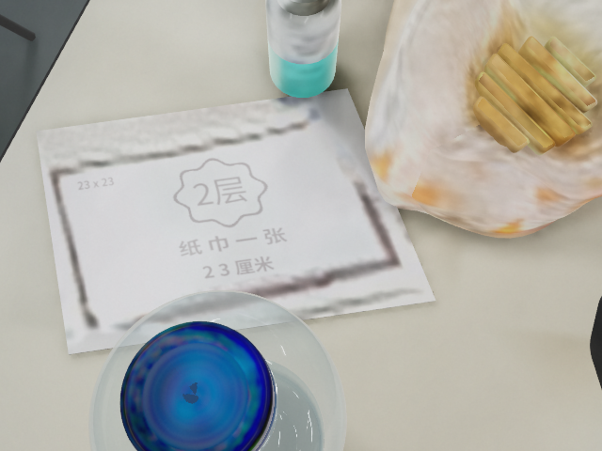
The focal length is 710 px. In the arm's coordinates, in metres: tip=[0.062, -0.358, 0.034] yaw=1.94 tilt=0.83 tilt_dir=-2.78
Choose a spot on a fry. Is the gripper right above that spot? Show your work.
Fry: pixel (548, 63)
Where the gripper would land: (292, 387)
Offset right in the image: about 0.127 m
Offset up in the image: about 0.177 m
Image right, in the arm's axes = (cos(yaw), sin(yaw)) = (cos(1.94), sin(1.94)) = (-0.361, 0.933)
Image up, in the arm's axes = (-sin(yaw), cos(yaw)) = (-0.933, -0.361)
Move = offset right * image right + offset up * image up = 0.127 * (-0.361, 0.933) + 0.177 * (-0.933, -0.361) = (-0.211, 0.055) m
Goal = tip + move = (0.062, -0.358) + (-0.211, 0.055) = (-0.149, -0.303) m
Distance to move = sqrt((-0.211)^2 + 0.055^2) = 0.218 m
Lined up (within 0.02 m)? 0.218 >= 0.02, so no
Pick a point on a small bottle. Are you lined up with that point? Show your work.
Small bottle: pixel (291, 44)
Where the gripper would land: (292, 387)
Offset right in the image: about -0.003 m
Offset up in the image: about 0.179 m
Image right, in the arm's axes = (cos(yaw), sin(yaw)) = (cos(1.94), sin(1.94)) = (-0.361, 0.933)
Image up, in the arm's axes = (-sin(yaw), cos(yaw)) = (-0.933, -0.361)
Move = offset right * image right + offset up * image up = -0.003 * (-0.361, 0.933) + 0.179 * (-0.933, -0.361) = (-0.166, -0.067) m
Goal = tip + move = (0.062, -0.358) + (-0.166, -0.067) = (-0.104, -0.425) m
Distance to move = sqrt((-0.166)^2 + (-0.067)^2) = 0.179 m
Lined up (within 0.02 m)? 0.179 >= 0.02, so no
